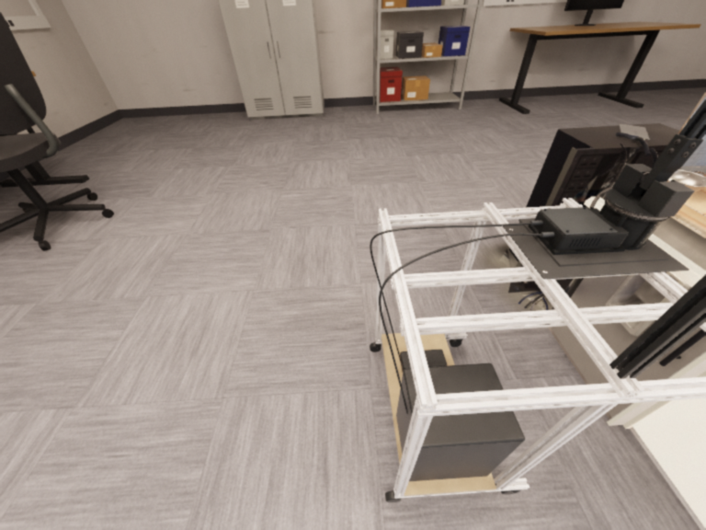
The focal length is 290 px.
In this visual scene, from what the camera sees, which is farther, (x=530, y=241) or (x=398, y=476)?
(x=398, y=476)

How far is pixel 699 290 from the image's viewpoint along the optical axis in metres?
0.277

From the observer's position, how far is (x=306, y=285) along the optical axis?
1357 millimetres

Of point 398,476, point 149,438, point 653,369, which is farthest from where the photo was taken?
point 149,438

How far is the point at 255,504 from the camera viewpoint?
760 millimetres

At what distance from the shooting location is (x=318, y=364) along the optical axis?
1052mm

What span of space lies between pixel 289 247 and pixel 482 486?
50.18 inches

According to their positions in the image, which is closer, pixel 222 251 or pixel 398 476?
pixel 398 476

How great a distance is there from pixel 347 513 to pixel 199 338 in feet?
2.659

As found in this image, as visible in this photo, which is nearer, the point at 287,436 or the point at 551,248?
the point at 551,248

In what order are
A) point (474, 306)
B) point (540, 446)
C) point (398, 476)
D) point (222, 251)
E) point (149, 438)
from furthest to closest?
point (222, 251) > point (474, 306) > point (149, 438) > point (398, 476) > point (540, 446)

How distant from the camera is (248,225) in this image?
175.7cm

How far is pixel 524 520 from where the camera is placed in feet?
2.355

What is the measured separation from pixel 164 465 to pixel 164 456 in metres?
0.023

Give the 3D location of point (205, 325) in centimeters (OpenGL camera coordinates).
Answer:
(-61.6, -25.1, -120.5)

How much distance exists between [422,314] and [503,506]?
63.1 centimetres

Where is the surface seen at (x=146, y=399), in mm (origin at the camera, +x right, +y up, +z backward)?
(-700, -457, -979)

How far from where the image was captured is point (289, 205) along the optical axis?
75.66 inches

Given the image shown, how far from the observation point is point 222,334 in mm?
1168

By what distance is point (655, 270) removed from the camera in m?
0.502

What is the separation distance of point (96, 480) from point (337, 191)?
5.825ft

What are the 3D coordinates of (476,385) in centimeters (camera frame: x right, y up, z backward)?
(26.6, -26.0, -62.1)

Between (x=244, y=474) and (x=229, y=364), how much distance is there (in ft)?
1.208
